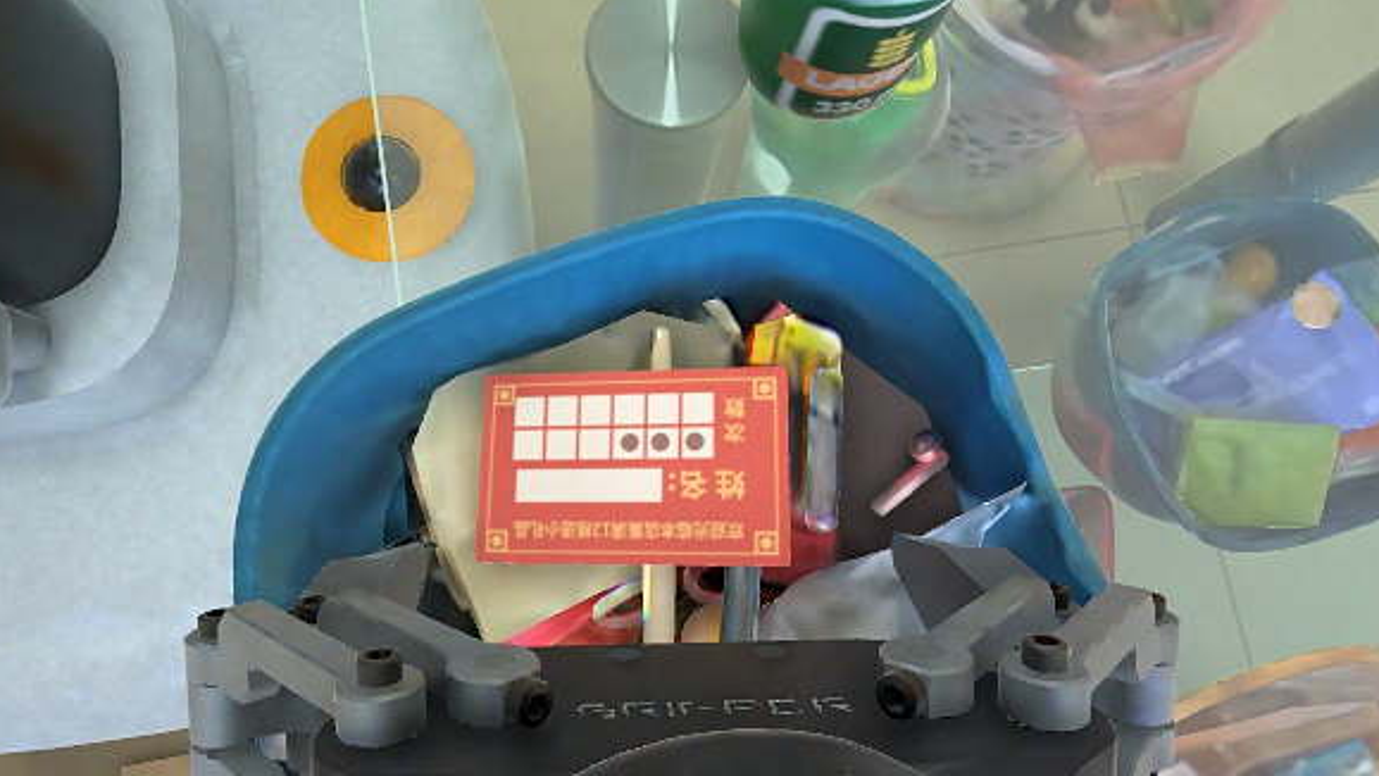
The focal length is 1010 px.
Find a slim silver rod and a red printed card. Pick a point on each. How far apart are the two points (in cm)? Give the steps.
Slim silver rod: pixel (746, 629), depth ≈ 26.8 cm
Red printed card: pixel (582, 484), depth ≈ 28.6 cm
Difference across the image ≈ 5.7 cm
Depth difference = 28.6 - 26.8 = 1.8 cm
Straight-line distance = √(difference across the image² + depth difference²) = √(5.7² + 1.8²) = 6.0 cm
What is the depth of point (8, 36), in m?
0.380
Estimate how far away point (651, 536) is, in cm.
27.8
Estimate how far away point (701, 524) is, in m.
0.276
